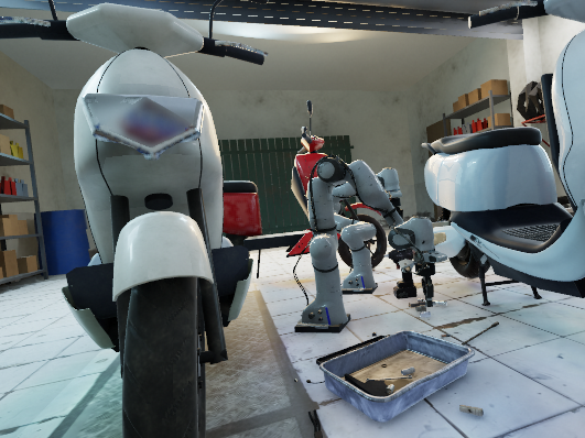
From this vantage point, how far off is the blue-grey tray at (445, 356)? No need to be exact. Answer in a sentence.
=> I'd estimate 103 centimetres.
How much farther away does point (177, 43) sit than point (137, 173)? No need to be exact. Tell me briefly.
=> Roughly 30 centimetres farther from the camera.
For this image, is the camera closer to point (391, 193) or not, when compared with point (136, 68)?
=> no
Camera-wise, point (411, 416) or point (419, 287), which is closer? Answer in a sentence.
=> Point (411, 416) is closer to the camera.
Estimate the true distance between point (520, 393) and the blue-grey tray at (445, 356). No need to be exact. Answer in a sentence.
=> It comes to 24 centimetres.
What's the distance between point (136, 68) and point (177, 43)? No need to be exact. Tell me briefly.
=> Around 27 centimetres, point to point.
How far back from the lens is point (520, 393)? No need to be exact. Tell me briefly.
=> 81 centimetres, roughly.
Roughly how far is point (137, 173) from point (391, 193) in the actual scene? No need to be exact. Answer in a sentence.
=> My estimate is 151 centimetres.
